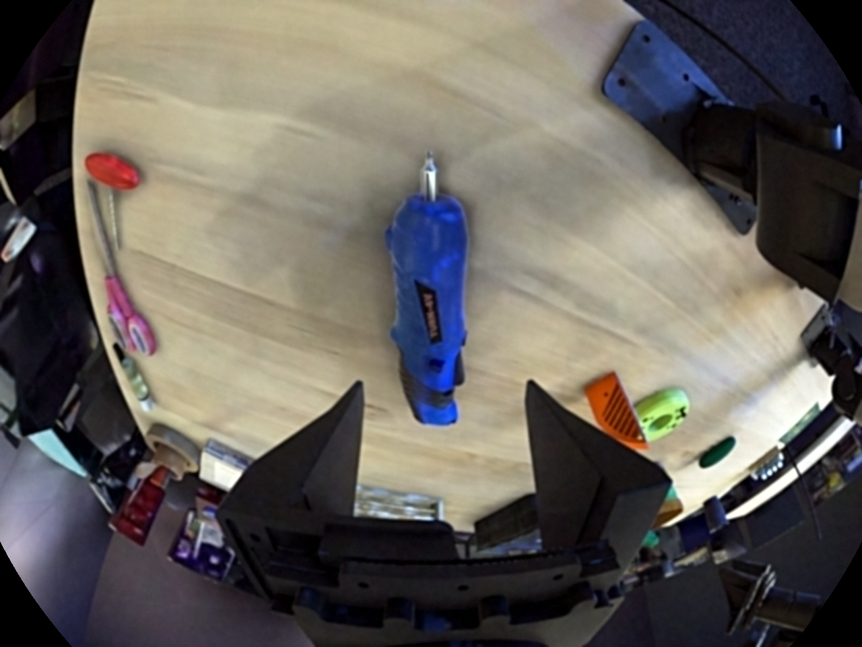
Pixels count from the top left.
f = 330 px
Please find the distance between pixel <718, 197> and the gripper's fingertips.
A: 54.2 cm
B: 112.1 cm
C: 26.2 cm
C
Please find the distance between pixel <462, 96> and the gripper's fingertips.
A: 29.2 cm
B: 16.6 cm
B
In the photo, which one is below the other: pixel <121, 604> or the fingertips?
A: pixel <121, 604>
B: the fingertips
A
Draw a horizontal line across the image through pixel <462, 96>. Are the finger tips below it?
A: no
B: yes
B
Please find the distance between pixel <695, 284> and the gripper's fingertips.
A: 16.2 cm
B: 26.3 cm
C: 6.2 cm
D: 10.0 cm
B
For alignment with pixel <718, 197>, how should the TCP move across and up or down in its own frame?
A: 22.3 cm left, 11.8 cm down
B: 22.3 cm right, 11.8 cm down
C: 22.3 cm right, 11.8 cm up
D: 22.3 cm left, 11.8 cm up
C
